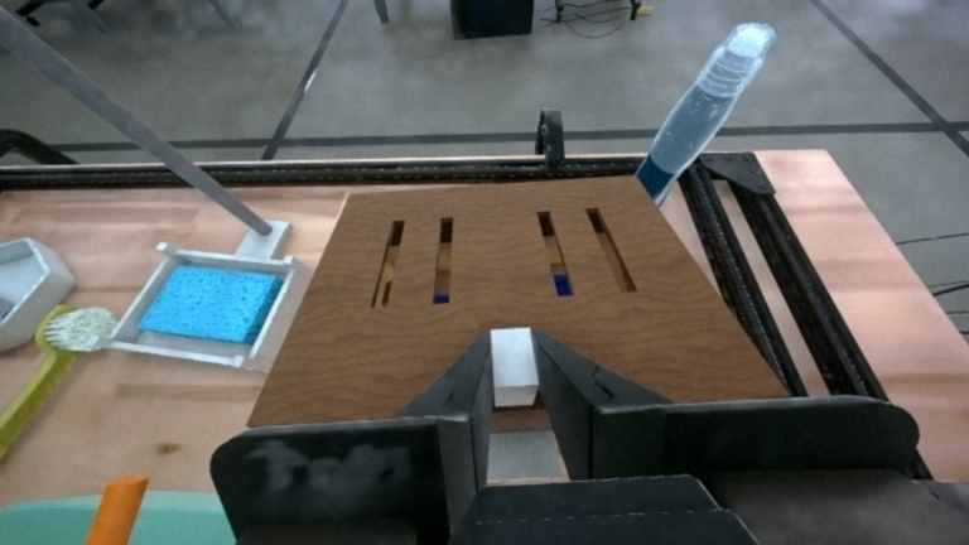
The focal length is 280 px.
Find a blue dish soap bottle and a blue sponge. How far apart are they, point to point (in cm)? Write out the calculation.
Blue dish soap bottle: pixel (661, 165), depth ≈ 21.6 cm
Blue sponge: pixel (201, 313), depth ≈ 24.9 cm
Offset across the image ≈ 40.6 cm
Depth offset = 24.9 - 21.6 = 3.3 cm
Distance = √(offset across the image² + depth offset²) = √(40.6² + 3.3²) = 40.7 cm
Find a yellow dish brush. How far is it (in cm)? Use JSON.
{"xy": [63, 342], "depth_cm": 23.6}
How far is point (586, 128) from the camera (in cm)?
158.7
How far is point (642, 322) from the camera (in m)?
0.12
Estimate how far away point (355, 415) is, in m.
0.10
